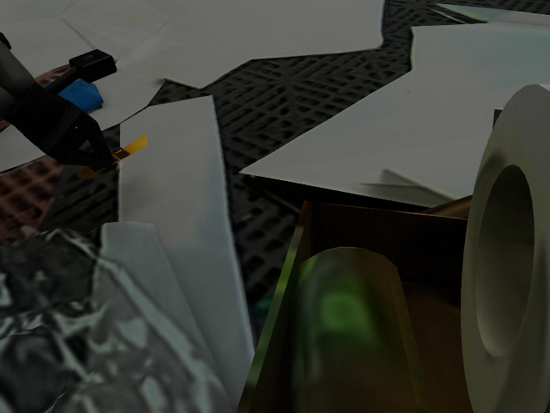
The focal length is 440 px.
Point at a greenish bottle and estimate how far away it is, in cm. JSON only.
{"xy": [359, 401], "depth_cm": 19.5}
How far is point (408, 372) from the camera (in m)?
0.211
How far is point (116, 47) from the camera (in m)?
1.116
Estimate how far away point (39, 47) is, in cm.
115.4
